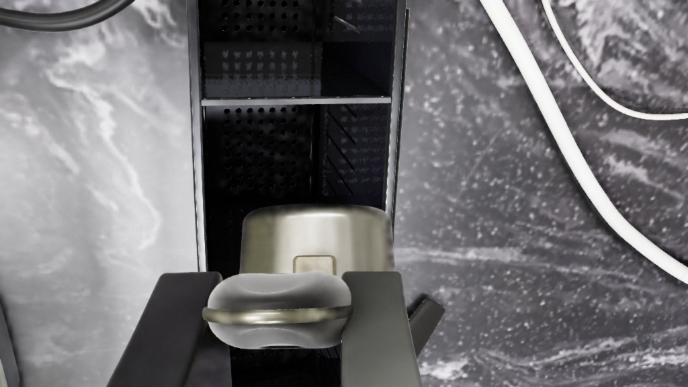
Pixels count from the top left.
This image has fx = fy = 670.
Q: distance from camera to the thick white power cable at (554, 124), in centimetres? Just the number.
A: 33.7
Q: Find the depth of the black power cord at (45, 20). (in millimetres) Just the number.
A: 246
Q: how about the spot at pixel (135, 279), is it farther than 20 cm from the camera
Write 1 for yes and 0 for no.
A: 1
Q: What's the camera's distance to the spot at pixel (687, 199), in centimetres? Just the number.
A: 39.0
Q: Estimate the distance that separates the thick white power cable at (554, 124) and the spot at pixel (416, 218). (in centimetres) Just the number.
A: 8.4
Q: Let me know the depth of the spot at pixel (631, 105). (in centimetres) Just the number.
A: 35.6
